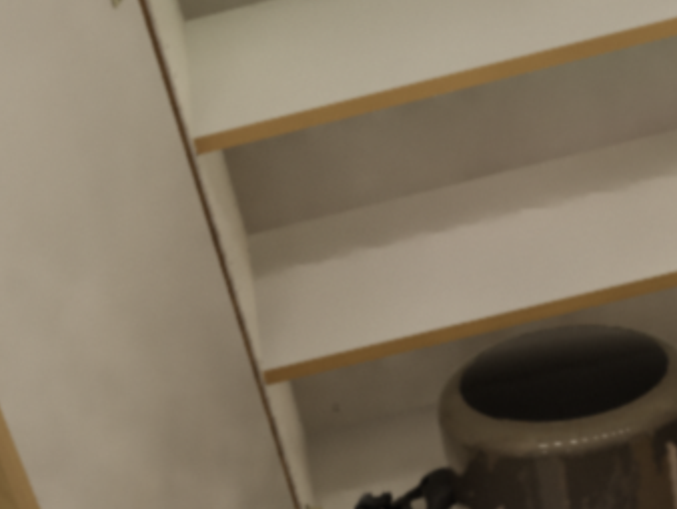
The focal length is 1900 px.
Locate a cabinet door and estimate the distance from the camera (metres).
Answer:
(119, 239), 1.713 metres

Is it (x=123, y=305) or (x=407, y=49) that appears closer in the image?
(x=123, y=305)

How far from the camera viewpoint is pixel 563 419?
2045 mm

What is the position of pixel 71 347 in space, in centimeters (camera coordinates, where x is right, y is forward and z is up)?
(-22.7, 161.2, -7.9)

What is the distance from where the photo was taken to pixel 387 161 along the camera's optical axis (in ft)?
7.416

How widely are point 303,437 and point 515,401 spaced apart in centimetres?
39.0

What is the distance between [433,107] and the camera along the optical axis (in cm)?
223.1

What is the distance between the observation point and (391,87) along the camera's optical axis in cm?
188.8

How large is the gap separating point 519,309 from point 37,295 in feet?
2.113

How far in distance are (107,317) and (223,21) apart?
54.8 centimetres

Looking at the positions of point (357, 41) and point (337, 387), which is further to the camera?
point (337, 387)

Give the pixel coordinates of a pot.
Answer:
(589, 471)

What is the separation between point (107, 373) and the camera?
167.4cm

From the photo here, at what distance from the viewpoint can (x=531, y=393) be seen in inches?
83.25

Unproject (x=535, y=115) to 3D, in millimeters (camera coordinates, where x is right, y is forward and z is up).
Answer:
(231, 2249, 163)

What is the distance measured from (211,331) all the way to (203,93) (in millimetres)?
256

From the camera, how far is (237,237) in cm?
214.7

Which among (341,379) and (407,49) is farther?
(341,379)

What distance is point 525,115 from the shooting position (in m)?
2.247
